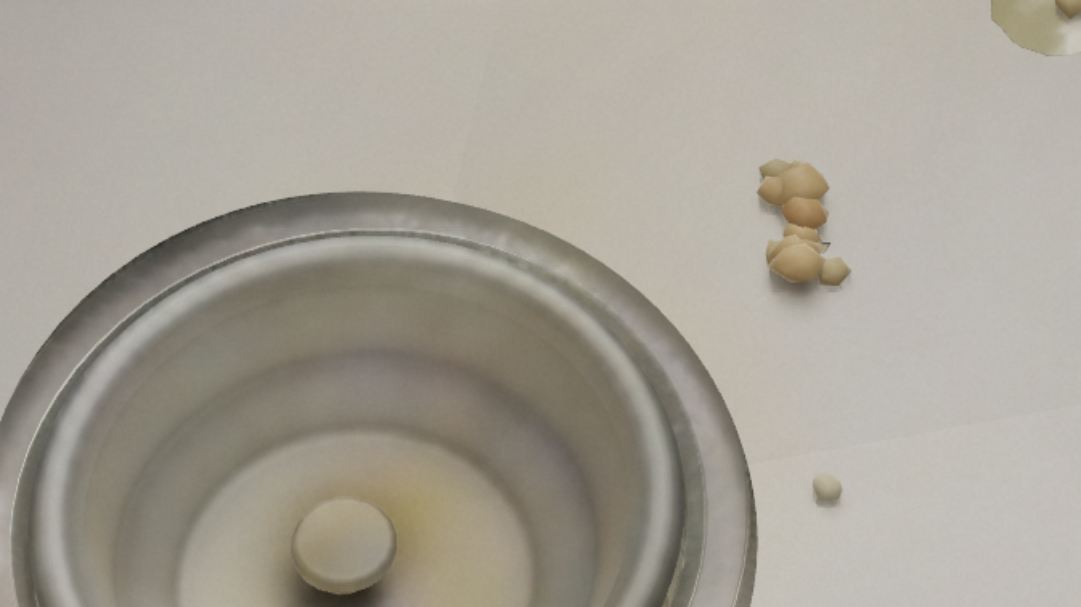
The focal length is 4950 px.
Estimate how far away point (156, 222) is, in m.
0.602
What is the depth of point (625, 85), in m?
0.613
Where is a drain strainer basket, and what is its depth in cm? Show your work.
Pixel: (477, 495)
Edges: (29, 517), (684, 517)
Span in the image = 684 - 29 = 655 px
Actual span ≈ 7.8 cm
Depth = focal length · actual span / span in the image = 4950 · 7.8 / 655 = 58.9 cm
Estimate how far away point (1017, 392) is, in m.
0.594
